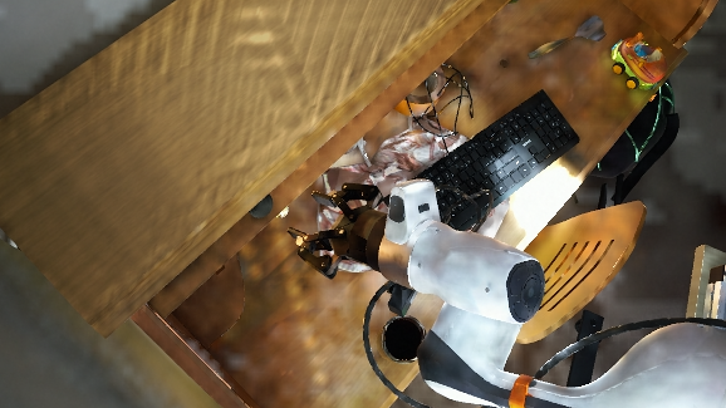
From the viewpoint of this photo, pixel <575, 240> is one thousand two hundred twenty-seven millimetres away.
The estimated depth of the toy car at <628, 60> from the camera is one thousand two hundred five millimetres.
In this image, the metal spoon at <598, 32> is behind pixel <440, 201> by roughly two hundred twenty-eight millimetres.
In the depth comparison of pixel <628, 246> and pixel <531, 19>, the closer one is pixel <628, 246>.
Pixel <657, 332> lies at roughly five hundred sixty-eight millimetres from the camera.
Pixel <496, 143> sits one thousand ninety millimetres from the camera.
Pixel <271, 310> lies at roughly nine hundred fifty-six millimetres from the camera.
